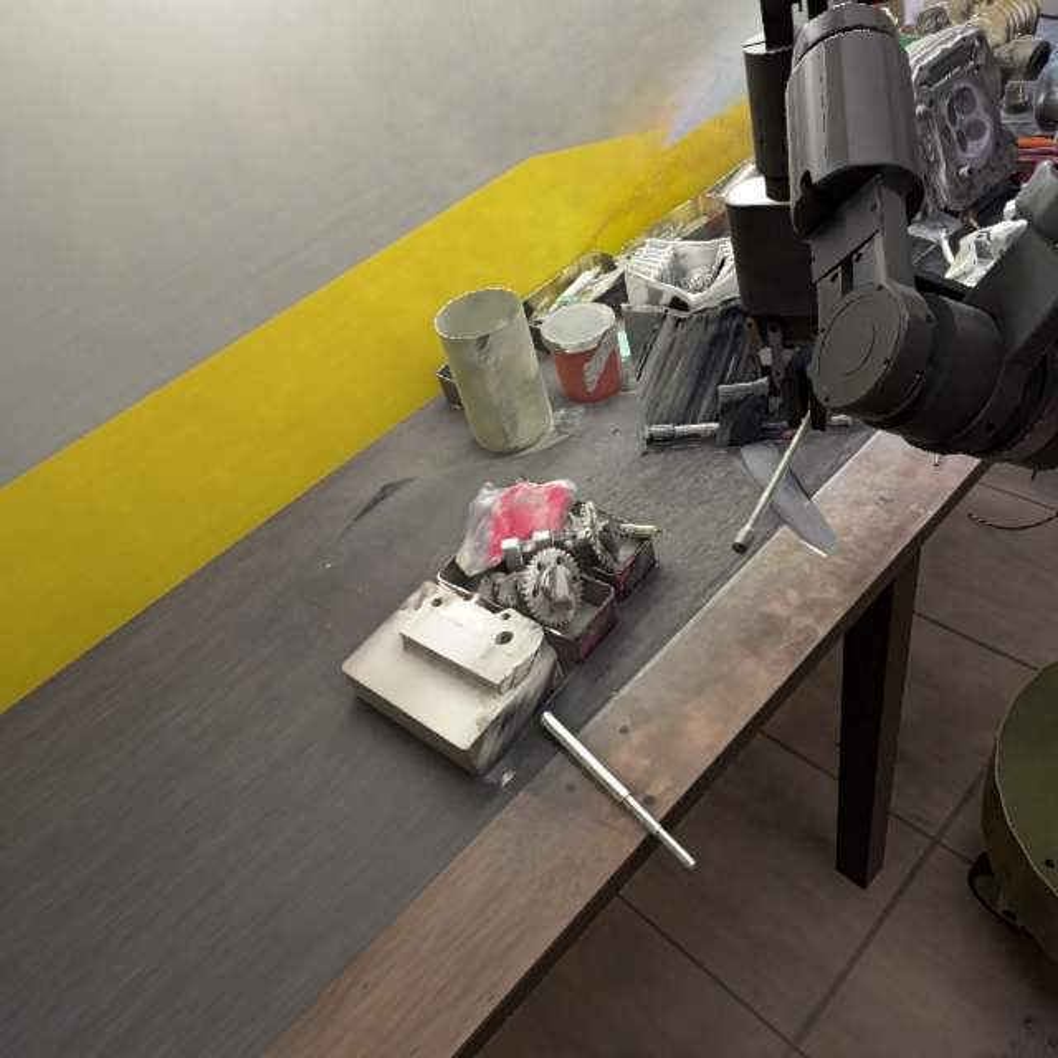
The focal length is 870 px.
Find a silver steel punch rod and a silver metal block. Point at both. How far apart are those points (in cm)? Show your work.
Silver steel punch rod: at (690, 863), depth ≈ 61.3 cm
Silver metal block: at (442, 698), depth ≈ 72.4 cm
Gap across the image ≈ 20.8 cm
Depth gap = 72.4 − 61.3 = 11.1 cm
Straight-line distance = √(gap across the image² + depth gap²) = √(20.8² + 11.1²) = 23.6 cm
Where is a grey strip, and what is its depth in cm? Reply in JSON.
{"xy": [814, 529], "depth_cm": 81.0}
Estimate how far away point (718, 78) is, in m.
1.241
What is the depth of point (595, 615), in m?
0.754
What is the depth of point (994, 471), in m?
2.163
